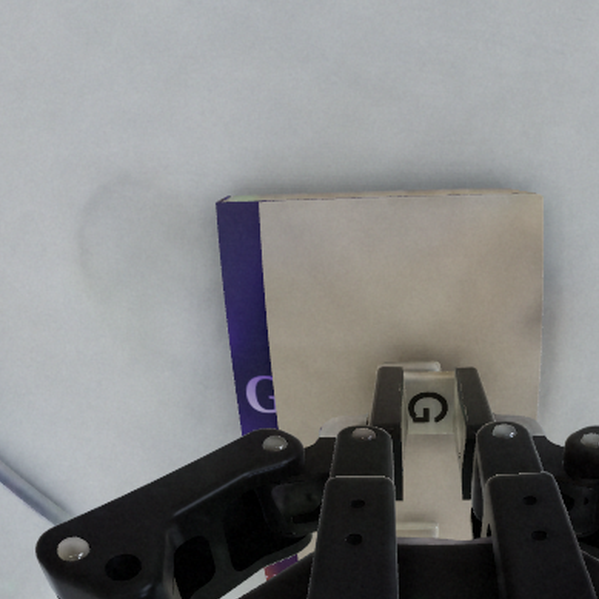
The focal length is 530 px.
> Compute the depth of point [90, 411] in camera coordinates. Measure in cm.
23.8 centimetres
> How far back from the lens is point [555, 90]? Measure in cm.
16.4 centimetres
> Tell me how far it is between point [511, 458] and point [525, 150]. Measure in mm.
121 millimetres
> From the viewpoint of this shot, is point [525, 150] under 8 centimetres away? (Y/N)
N
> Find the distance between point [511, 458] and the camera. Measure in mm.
96 millimetres
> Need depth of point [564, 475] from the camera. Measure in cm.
9.7 centimetres
